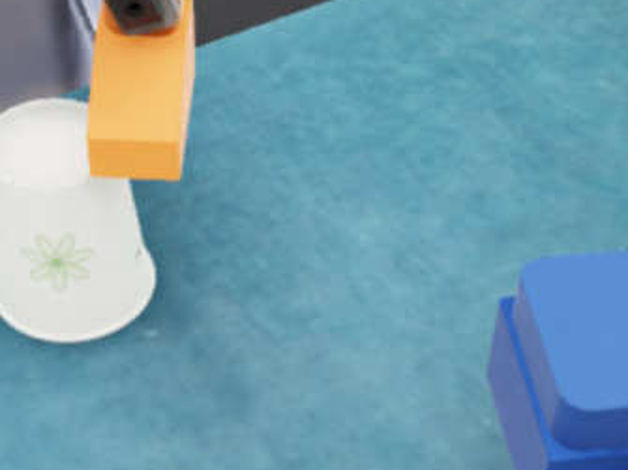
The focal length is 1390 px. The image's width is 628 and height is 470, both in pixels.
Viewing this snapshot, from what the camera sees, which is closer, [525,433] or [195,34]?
[525,433]

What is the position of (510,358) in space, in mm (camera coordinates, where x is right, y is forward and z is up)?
(61, 432, -38)

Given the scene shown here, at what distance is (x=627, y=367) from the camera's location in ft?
1.30

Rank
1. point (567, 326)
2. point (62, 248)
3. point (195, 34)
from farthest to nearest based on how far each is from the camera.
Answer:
point (195, 34)
point (62, 248)
point (567, 326)

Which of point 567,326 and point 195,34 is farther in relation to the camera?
point 195,34

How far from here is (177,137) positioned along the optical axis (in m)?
0.48

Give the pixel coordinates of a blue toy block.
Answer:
(619,319)

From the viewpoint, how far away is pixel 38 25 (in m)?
0.87

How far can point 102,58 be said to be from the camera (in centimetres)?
49.0

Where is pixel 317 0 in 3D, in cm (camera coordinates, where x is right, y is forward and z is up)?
(0.2, 90.2, 15.2)

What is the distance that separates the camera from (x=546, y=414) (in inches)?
15.93

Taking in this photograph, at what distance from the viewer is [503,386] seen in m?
0.44

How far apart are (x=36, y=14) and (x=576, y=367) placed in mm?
558

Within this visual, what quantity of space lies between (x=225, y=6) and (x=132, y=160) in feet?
1.30

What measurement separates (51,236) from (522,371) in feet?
0.68

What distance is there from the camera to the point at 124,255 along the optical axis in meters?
0.57

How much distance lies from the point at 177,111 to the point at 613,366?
0.587 feet

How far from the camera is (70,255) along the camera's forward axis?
0.55 m
